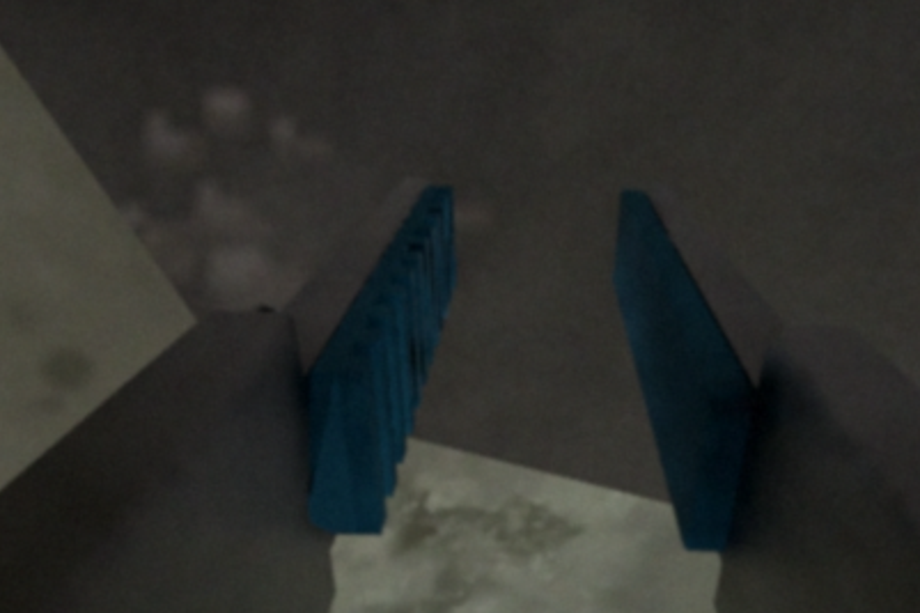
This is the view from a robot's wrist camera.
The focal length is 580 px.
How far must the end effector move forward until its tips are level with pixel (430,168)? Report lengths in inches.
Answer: Close to 3.8 in.
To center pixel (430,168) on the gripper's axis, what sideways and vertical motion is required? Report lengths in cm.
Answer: The gripper should go 3.4 cm left and 1.6 cm down.
